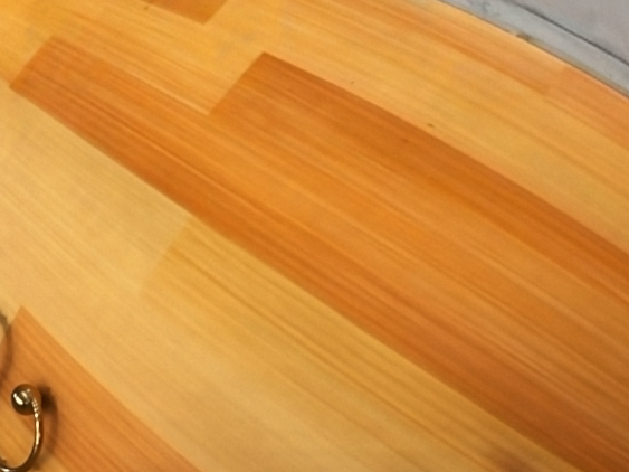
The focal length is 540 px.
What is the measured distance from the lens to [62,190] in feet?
0.61

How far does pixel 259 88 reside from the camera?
0.595 feet

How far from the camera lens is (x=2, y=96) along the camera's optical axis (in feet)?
0.70

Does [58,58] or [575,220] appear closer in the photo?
[575,220]

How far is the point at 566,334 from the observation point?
0.442 ft

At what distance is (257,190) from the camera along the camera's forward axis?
0.17 metres

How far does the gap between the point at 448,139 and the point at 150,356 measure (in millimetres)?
111

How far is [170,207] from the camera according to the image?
0.569 ft

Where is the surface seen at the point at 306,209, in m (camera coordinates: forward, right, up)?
(0.163, -0.002, 0.008)

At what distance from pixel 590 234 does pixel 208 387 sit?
0.12 metres

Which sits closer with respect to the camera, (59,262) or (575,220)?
(575,220)

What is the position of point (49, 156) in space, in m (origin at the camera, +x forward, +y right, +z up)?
(0.194, -0.103, 0.033)

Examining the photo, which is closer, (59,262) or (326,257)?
(326,257)

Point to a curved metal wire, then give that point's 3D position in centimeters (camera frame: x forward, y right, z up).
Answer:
[27,397], at (15.3, -9.3, -4.7)

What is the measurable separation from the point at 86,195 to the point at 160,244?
3.9cm

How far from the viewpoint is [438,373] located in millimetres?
139

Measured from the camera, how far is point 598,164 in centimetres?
14.9

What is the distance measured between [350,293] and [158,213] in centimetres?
6.9
